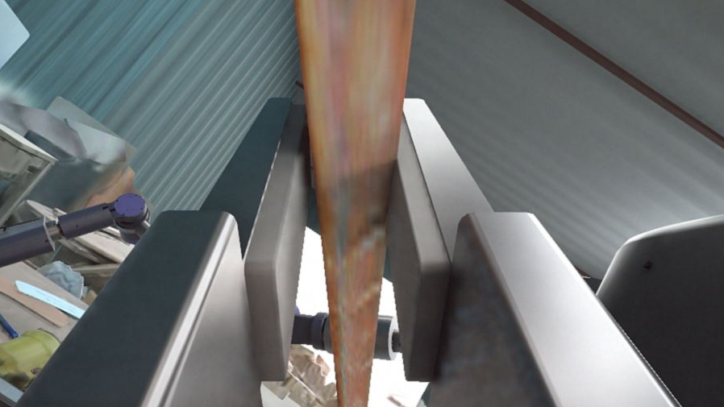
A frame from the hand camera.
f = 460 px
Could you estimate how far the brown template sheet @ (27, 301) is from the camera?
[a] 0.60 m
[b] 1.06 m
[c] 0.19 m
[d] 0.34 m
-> b
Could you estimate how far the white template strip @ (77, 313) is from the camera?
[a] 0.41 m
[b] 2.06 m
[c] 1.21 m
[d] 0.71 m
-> c
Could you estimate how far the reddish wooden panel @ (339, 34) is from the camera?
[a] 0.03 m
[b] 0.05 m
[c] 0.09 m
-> b
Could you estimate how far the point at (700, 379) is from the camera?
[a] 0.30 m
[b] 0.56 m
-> a
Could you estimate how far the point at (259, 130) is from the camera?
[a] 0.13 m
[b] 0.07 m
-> b
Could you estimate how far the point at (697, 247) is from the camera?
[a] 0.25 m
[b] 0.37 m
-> b
